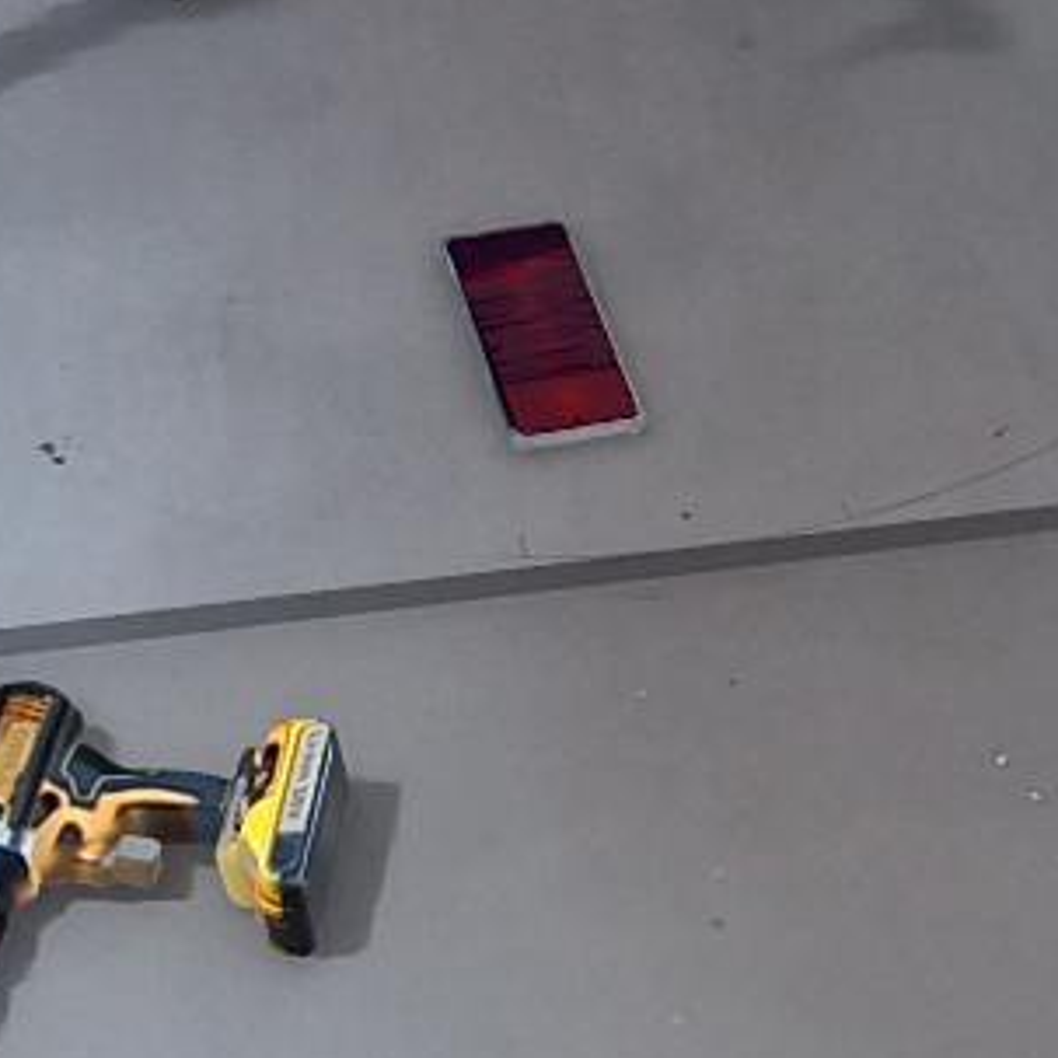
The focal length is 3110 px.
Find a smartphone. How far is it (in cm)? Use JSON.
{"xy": [542, 302], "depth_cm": 191.1}
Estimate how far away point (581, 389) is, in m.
1.878
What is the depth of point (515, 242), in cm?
193.4
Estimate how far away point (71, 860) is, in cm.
164.5
